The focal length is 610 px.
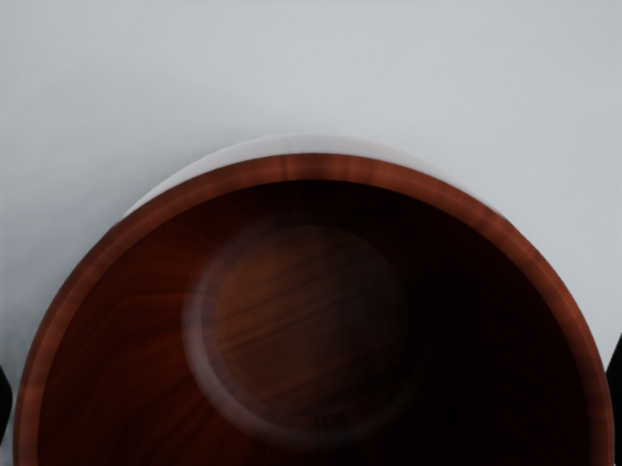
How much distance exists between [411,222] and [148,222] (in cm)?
7.5

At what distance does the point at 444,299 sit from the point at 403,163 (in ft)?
0.23

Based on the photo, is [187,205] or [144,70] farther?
[144,70]

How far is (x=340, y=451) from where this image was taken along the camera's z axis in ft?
0.43

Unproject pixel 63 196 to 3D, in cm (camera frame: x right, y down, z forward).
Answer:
(-5.8, -0.9, 14.4)

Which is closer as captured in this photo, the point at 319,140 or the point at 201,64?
the point at 319,140

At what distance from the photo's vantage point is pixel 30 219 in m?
0.14

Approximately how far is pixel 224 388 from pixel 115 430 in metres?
0.04

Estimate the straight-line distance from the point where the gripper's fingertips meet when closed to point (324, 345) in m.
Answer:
0.04

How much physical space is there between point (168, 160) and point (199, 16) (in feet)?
0.11

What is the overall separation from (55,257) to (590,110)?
0.427 ft

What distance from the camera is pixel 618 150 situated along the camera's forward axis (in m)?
0.14

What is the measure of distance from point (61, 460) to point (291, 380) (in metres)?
0.07

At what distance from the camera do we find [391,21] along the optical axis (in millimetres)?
141

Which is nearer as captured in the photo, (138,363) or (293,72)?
(138,363)

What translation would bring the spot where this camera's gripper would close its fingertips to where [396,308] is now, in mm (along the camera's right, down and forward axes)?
(20, -3, 36)

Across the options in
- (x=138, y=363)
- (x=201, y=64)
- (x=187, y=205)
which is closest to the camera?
(x=187, y=205)

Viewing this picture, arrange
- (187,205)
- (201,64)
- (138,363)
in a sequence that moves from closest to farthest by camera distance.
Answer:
(187,205)
(138,363)
(201,64)

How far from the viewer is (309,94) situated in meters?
0.14

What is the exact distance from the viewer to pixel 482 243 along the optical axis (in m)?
0.10

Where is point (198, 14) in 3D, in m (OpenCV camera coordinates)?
(-0.026, -0.051, 0.141)

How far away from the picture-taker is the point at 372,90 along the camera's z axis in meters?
0.14

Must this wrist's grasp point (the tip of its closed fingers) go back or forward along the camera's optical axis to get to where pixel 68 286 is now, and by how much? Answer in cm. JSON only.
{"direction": "back", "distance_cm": 3.5}

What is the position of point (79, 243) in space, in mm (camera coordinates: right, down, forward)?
(-55, 2, 144)

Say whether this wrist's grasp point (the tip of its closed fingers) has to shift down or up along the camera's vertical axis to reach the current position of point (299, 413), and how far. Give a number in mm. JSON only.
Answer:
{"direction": "down", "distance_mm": 20}

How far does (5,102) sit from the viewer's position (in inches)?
5.60

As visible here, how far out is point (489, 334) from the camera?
115 millimetres
